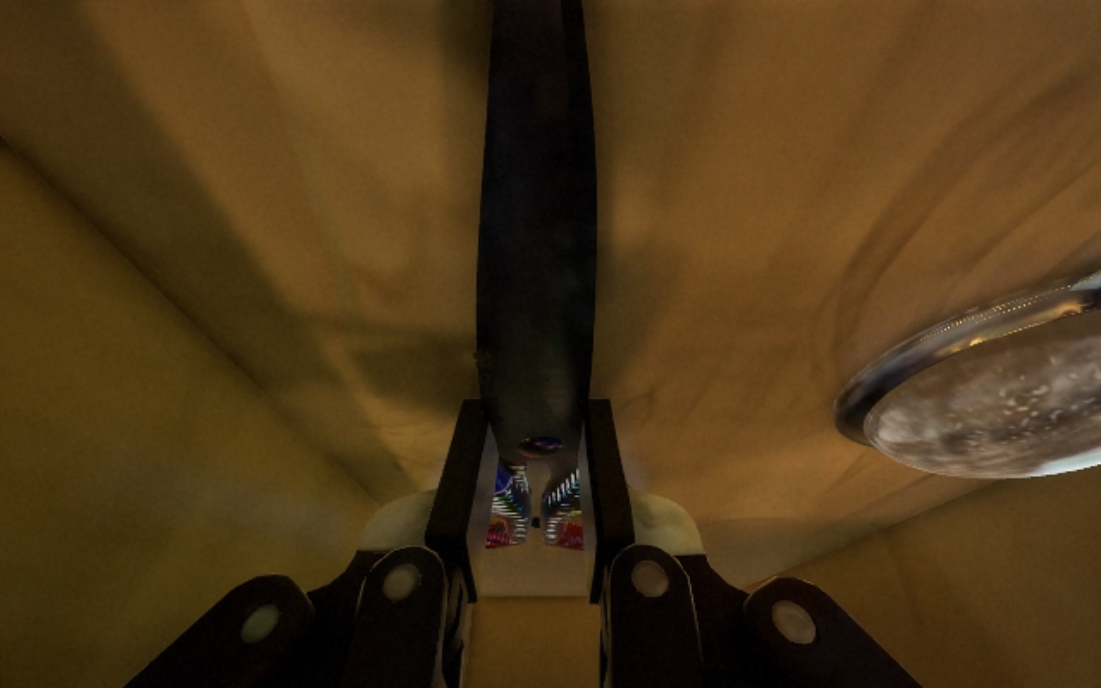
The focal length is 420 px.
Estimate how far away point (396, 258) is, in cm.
7.2
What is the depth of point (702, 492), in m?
0.167
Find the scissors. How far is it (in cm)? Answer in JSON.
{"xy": [527, 85], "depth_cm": 3.8}
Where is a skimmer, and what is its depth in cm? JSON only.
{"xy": [981, 396], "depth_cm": 8.3}
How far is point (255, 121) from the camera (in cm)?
5.4
